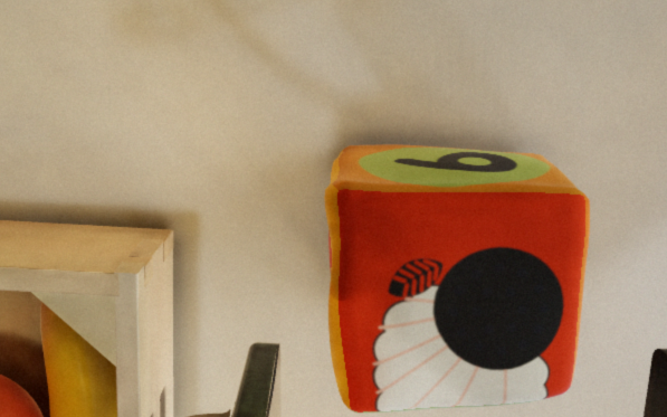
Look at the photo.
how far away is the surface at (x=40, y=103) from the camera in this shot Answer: The depth is 27.0 cm.
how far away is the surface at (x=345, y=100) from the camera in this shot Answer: The depth is 27.1 cm.
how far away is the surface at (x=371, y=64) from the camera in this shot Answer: The depth is 26.7 cm.
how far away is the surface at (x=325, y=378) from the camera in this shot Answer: The depth is 30.3 cm.
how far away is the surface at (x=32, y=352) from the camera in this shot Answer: The depth is 29.2 cm.
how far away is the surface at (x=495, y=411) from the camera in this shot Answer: The depth is 30.9 cm.
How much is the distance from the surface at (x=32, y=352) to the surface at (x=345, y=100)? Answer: About 17.6 cm, straight-line.
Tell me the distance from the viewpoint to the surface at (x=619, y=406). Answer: It's 30.8 cm away.
